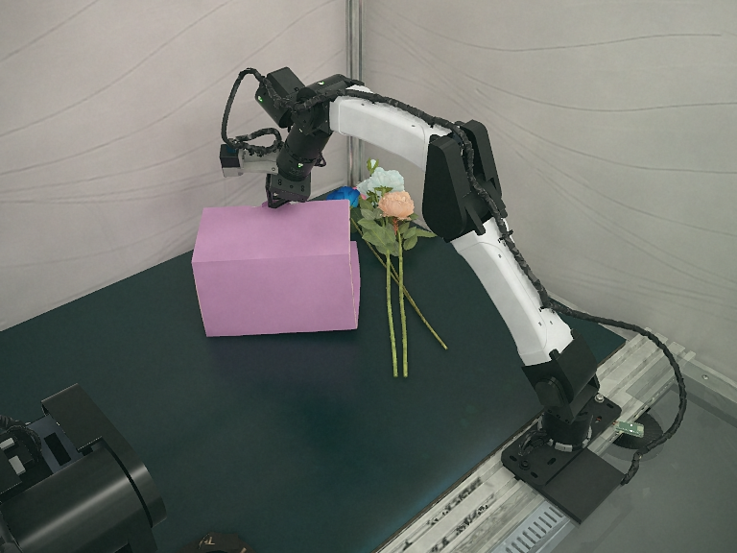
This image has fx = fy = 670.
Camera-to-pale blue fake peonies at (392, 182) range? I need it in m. 1.372
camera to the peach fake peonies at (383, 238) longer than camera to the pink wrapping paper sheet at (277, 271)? Yes.
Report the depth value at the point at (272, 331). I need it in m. 1.125
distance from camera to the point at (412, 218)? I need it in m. 1.350
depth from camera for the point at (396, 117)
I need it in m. 0.868
